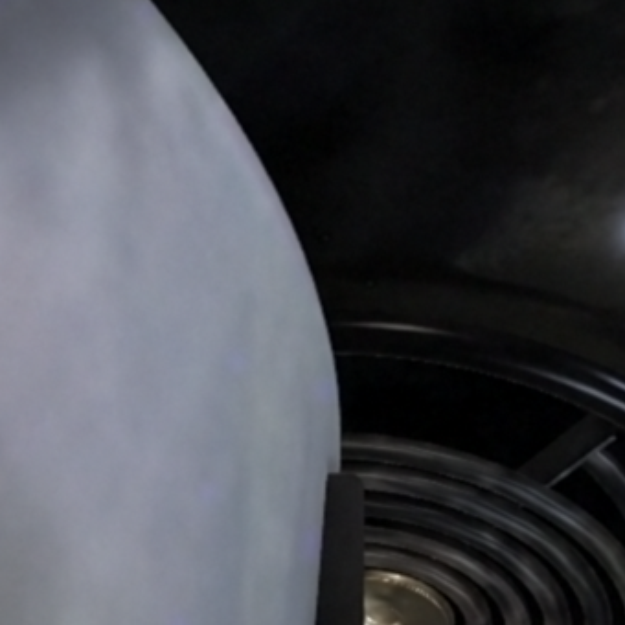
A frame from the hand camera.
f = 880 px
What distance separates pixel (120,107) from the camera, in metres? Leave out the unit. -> 0.080
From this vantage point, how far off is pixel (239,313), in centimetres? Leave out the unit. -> 8.8
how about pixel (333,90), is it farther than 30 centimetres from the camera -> no
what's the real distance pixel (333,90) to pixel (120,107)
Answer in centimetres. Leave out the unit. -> 9.8
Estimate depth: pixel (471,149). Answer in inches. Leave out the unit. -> 6.9
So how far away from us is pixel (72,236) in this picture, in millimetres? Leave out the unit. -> 67
